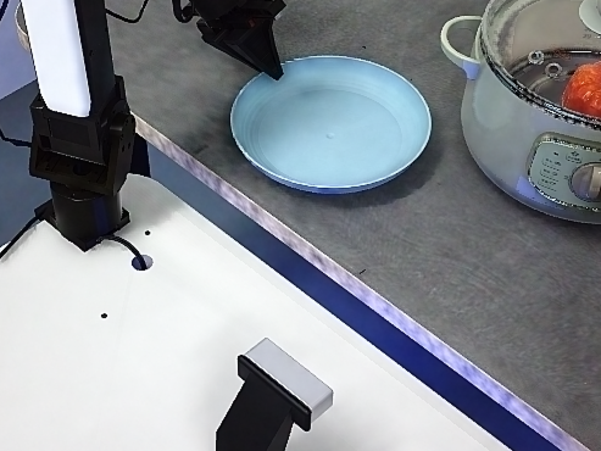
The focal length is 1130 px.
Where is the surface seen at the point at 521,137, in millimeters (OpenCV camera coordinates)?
(197, -79, 1007)

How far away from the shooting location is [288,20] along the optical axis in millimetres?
1270

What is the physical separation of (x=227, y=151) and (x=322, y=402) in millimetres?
399

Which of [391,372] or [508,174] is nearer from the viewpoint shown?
[391,372]

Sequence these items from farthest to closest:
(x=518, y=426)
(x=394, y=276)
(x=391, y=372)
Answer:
(x=518, y=426) → (x=394, y=276) → (x=391, y=372)

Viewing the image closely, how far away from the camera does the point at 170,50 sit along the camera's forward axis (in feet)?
4.033

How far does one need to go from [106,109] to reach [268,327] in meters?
0.232

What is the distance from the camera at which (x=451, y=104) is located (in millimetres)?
1180

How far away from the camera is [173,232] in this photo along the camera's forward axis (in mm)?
1050

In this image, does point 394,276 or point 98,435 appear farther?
point 394,276

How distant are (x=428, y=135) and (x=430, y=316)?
19.5cm

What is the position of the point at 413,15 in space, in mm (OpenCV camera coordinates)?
(128, -238, 1280)

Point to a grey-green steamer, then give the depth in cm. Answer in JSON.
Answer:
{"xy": [499, 128], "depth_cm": 102.6}

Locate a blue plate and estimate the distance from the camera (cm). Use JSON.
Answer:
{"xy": [307, 124], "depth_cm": 113.7}

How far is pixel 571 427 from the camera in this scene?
3.004 feet

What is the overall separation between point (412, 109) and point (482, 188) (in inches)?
4.40

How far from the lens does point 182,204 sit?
107.8cm

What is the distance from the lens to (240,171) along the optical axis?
3.632 feet

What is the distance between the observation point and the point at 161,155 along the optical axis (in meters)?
2.192
